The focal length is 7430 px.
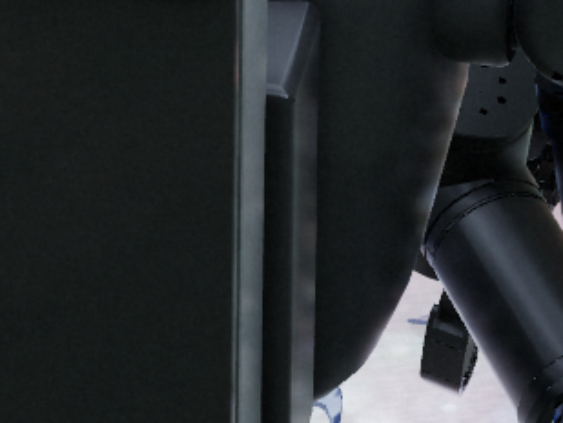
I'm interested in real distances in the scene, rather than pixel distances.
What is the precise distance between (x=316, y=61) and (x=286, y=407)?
191 mm

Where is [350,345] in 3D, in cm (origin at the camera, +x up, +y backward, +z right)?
(-7.2, -399.0, 3.7)

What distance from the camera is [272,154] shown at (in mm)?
3779

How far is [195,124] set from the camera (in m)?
3.686

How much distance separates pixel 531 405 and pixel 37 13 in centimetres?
55.0

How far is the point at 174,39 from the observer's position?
3.655 m

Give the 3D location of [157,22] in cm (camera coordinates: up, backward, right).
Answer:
(9.3, -365.1, -6.1)

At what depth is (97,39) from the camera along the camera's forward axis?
3663 millimetres

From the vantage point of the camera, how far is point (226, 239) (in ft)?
12.228

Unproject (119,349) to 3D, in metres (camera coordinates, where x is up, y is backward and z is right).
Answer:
(-0.070, -3.783, -0.082)

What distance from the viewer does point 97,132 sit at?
369.9 centimetres

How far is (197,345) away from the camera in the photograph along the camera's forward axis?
12.378 ft

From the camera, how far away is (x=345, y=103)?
385.7cm

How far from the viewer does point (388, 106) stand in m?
3.869
